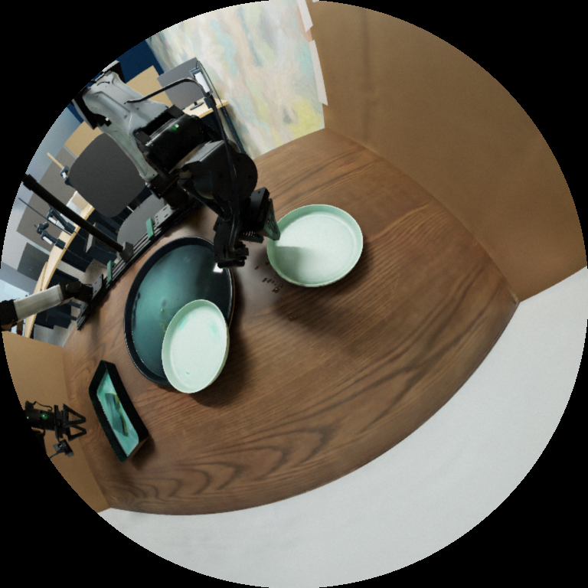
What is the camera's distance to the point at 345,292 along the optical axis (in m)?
0.361

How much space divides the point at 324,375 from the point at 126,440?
586mm

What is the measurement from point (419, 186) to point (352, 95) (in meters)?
0.320

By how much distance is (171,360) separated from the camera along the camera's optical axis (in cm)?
36.5

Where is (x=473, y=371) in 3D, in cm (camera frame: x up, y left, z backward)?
(-15.0, -34.6, -26.3)

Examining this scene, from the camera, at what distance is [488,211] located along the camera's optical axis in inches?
10.45

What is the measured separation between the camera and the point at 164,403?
35.3 centimetres

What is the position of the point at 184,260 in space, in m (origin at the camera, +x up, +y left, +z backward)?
(0.084, 0.276, -0.455)

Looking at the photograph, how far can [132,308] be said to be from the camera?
445mm

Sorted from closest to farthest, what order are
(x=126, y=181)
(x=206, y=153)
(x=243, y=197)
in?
(x=206, y=153) → (x=243, y=197) → (x=126, y=181)

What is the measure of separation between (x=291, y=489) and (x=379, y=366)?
0.294 meters

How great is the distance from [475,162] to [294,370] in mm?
543

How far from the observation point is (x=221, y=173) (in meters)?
0.170

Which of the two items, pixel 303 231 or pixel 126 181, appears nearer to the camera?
pixel 303 231

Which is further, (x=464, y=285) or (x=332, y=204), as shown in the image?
(x=332, y=204)

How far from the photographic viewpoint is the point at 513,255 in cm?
24.8

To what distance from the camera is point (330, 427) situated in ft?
0.957

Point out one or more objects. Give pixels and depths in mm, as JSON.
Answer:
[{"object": "rectangular box", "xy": [102, 378], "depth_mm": 392}, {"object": "pale green plate", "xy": [327, 256], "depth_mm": 376}]
